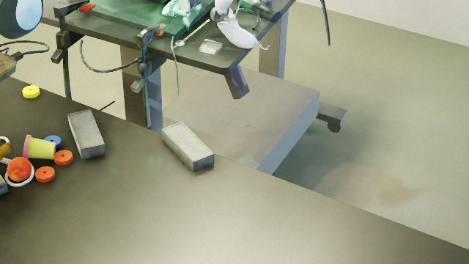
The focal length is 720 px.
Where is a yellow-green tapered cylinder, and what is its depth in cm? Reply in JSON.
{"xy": [34, 144], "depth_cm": 140.2}
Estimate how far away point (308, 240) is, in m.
1.268
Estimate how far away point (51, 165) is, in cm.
141.5
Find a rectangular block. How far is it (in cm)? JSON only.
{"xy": [184, 149], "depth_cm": 142.1}
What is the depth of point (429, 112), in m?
2.825
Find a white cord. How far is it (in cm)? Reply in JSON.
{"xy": [31, 176], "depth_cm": 137.4}
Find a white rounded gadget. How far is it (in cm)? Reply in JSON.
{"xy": [223, 20], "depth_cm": 157.3}
